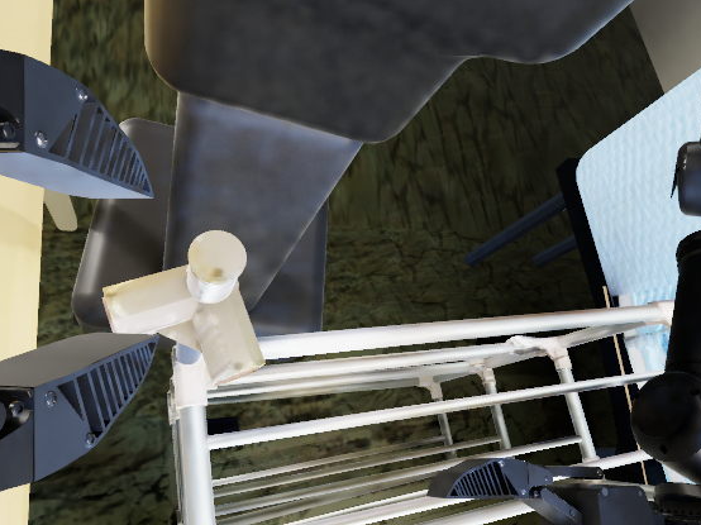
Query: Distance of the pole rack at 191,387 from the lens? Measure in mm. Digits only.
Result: 408
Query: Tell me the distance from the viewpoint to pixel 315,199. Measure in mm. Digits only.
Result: 563
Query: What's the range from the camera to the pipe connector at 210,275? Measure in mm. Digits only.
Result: 195
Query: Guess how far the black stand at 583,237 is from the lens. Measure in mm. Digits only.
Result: 1009
